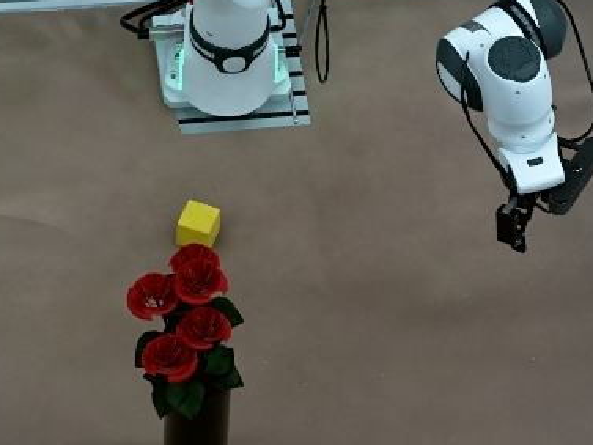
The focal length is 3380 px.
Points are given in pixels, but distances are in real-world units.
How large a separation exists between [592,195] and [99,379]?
32.01 inches

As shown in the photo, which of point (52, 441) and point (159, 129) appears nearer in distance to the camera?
point (52, 441)

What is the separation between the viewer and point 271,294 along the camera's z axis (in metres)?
4.94

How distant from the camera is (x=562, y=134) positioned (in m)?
5.16

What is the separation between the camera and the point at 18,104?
5141mm

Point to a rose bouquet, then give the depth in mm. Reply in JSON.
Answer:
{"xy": [186, 364], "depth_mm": 4391}

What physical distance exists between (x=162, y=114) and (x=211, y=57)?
0.15 meters

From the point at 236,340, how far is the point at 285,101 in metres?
0.47

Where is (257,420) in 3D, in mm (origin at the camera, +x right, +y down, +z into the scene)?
(-56, 281, 4796)

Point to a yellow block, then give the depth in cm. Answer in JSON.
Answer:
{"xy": [198, 216], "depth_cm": 495.7}

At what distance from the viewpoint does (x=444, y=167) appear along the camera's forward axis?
510.5 centimetres

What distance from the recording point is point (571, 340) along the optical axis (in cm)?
491.3

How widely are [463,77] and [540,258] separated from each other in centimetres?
66.2

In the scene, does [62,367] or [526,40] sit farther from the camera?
[62,367]

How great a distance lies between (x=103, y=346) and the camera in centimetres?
486.4

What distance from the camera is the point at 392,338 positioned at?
4.90 meters

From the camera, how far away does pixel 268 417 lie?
15.751 feet

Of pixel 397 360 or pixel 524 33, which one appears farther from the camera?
pixel 397 360

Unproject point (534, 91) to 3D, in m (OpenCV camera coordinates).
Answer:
(0.306, -0.168, 4.370)
